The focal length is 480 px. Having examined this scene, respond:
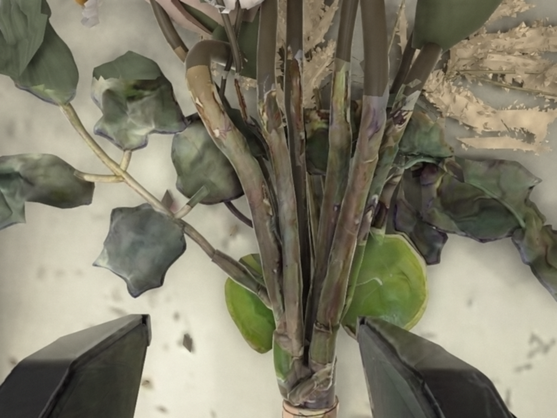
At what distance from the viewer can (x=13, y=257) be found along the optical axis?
0.128 m

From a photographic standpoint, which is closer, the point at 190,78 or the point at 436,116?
the point at 190,78

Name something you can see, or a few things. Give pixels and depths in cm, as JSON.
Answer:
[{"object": "pink flower bouquet", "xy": [277, 316], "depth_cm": 9.3}]

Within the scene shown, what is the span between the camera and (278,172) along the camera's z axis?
0.083m

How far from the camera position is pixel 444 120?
9.3 centimetres

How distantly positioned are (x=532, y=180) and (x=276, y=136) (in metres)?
0.065

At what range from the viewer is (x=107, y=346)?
6.9 centimetres

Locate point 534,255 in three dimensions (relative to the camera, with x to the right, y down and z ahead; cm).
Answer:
(5.7, 1.0, 10.7)

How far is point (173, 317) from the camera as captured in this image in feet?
0.411

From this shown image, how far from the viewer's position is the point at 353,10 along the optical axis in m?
0.085

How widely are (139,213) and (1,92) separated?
65 millimetres

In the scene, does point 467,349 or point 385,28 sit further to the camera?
point 467,349

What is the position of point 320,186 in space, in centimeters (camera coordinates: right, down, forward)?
(1.0, -0.6, 12.0)

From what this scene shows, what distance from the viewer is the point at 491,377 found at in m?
0.120

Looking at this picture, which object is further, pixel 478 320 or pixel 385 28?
pixel 478 320

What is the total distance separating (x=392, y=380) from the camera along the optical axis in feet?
0.221

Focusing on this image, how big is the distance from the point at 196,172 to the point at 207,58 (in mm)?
22

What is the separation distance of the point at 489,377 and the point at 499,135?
60 mm
